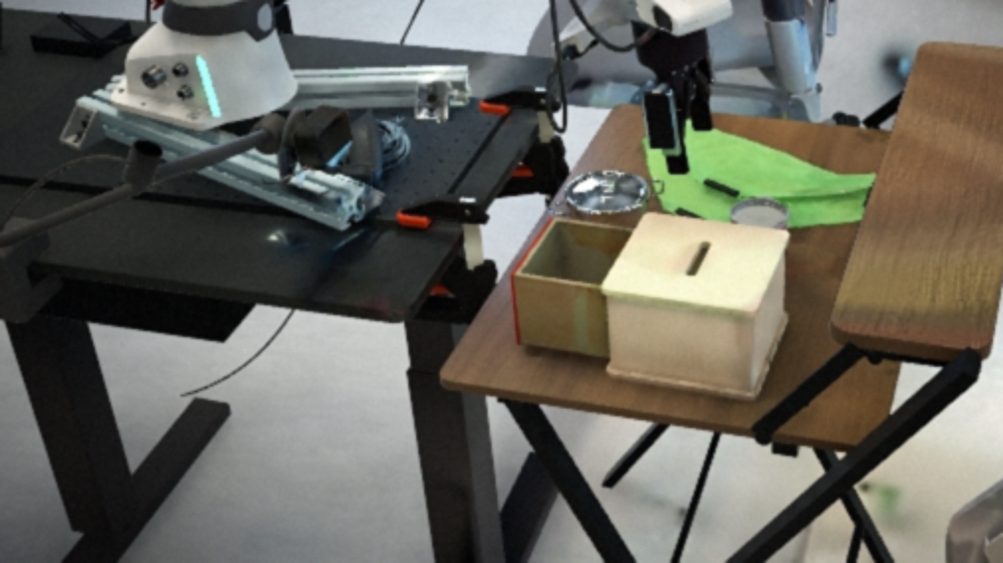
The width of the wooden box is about 0.18 metres.
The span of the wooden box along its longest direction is 0.29 metres.
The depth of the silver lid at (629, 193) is 1.71 metres.
